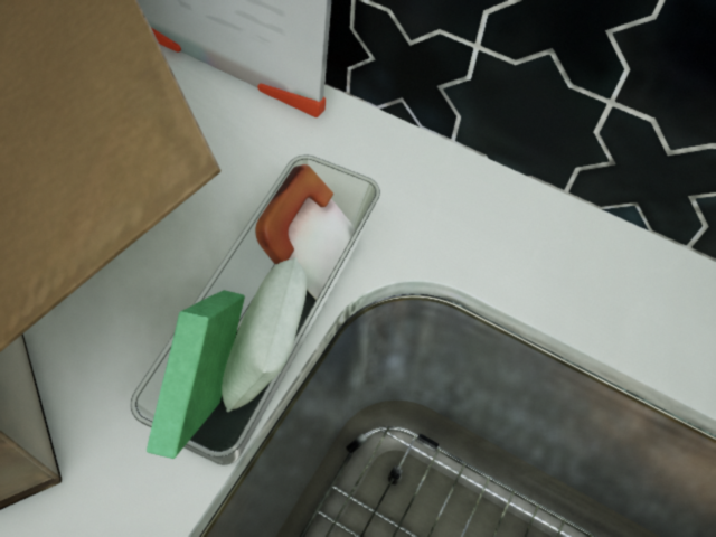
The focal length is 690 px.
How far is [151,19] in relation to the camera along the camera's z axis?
0.65 meters

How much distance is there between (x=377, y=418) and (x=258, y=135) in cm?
31.0

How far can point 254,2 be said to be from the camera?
56.9 cm

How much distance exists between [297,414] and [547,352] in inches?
7.80

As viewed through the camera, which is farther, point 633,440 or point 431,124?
point 431,124

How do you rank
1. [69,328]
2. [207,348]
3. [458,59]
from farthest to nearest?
[458,59] → [69,328] → [207,348]

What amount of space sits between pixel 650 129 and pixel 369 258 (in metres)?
0.23

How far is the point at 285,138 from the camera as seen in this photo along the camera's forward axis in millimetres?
609

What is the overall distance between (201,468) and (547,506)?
0.38 m

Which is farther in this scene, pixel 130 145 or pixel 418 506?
pixel 418 506

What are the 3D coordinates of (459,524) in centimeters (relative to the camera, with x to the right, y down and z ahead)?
(9.9, 25.0, 67.9)

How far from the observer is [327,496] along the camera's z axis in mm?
665

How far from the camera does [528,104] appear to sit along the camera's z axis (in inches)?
21.34

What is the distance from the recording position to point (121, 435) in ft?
1.52

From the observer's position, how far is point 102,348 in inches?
19.51

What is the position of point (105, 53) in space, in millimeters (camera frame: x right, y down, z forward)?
(-113, -97, 311)

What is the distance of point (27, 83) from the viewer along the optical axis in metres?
0.33
